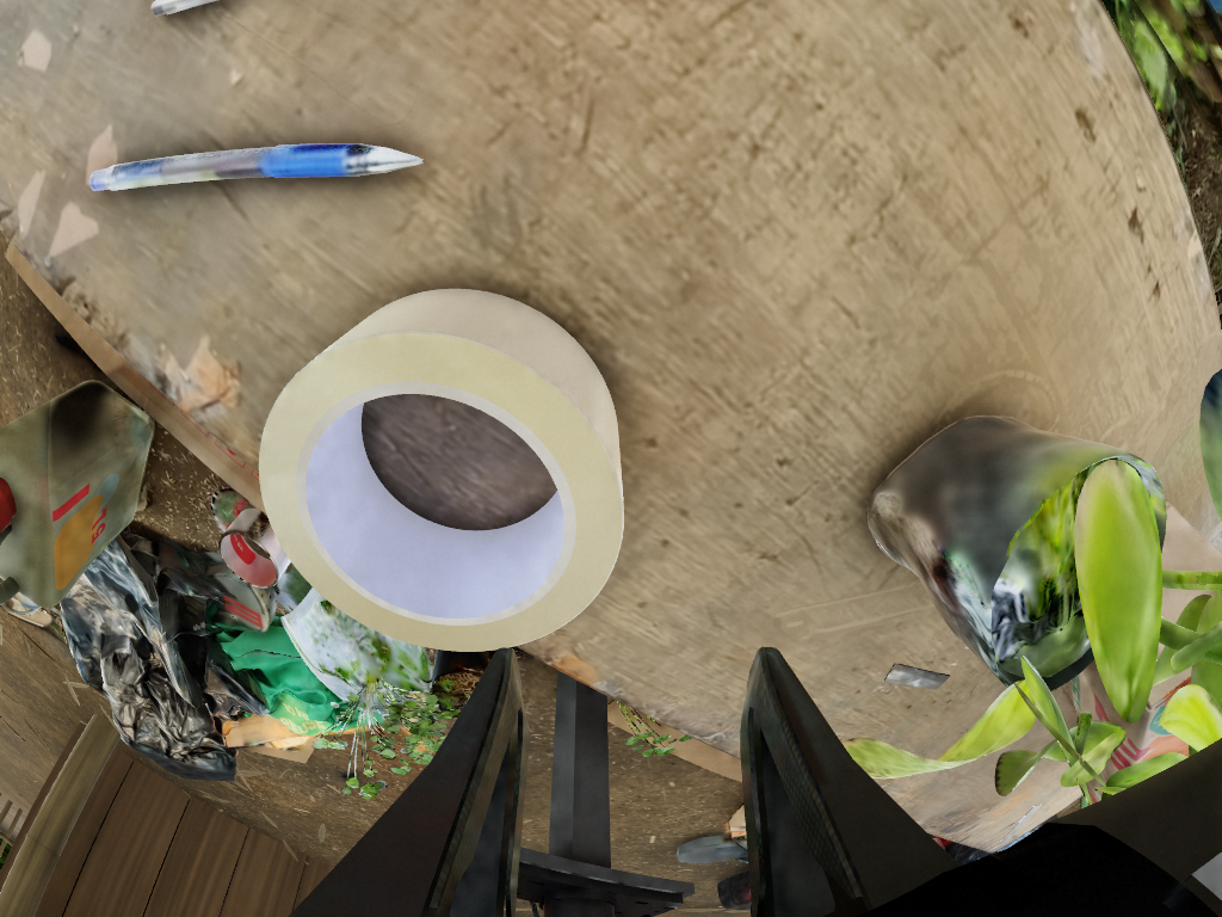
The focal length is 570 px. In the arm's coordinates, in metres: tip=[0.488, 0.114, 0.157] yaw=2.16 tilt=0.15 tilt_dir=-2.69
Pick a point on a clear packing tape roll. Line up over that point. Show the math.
Clear packing tape roll: at (356, 542)
Going straight down, the gripper lands at: (618, 450)
Offset right in the image ≈ -0.087 m
Offset up in the image ≈ -0.015 m
Image right, in the arm's axes = (cos(yaw), sin(yaw)) = (cos(2.16), sin(2.16)) = (-0.556, 0.831)
Image up, in the arm's axes = (-sin(yaw), cos(yaw)) = (-0.831, -0.556)
Move = offset right * image right + offset up * image up = -0.087 * (-0.556, 0.831) + (-0.015) * (-0.831, -0.556) = (0.061, -0.064) m
New position = tip + move = (0.488, 0.114) + (0.061, -0.064) = (0.549, 0.050) m
Distance to move = sqrt(0.061^2 + (-0.064)^2) = 0.088 m
Already lined up (within 0.02 m)? 0.088 >= 0.02, so no
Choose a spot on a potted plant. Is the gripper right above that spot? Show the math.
Potted plant: at (1055, 568)
Going straight down, the gripper lands at: (618, 450)
Offset right in the image ≈ 0.124 m
Offset up in the image ≈ 0.002 m
Image right, in the arm's axes = (cos(yaw), sin(yaw)) = (cos(2.16), sin(2.16)) = (-0.556, 0.831)
Image up, in the arm's axes = (-sin(yaw), cos(yaw)) = (-0.831, -0.556)
Move = offset right * image right + offset up * image up = 0.124 * (-0.556, 0.831) + 0.002 * (-0.831, -0.556) = (-0.071, 0.102) m
New position = tip + move = (0.488, 0.114) + (-0.071, 0.102) = (0.417, 0.216) m
Distance to move = sqrt((-0.071)^2 + 0.102^2) = 0.124 m
Lined up (within 0.02 m)? 0.124 >= 0.02, so no
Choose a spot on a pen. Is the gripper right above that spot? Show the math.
Pen: at (119, 179)
Going straight down, the gripper lands at: (618, 450)
Offset right in the image ≈ -0.173 m
Offset up in the image ≈ 0.116 m
Image right, in the arm's axes = (cos(yaw), sin(yaw)) = (cos(2.16), sin(2.16)) = (-0.556, 0.831)
Image up, in the arm's axes = (-sin(yaw), cos(yaw)) = (-0.831, -0.556)
Move = offset right * image right + offset up * image up = -0.173 * (-0.556, 0.831) + 0.116 * (-0.831, -0.556) = (0.000, -0.208) m
New position = tip + move = (0.488, 0.114) + (0.000, -0.208) = (0.488, -0.094) m
Distance to move = sqrt(0.000^2 + (-0.208)^2) = 0.208 m
Lined up (within 0.02 m)? 0.208 >= 0.02, so no
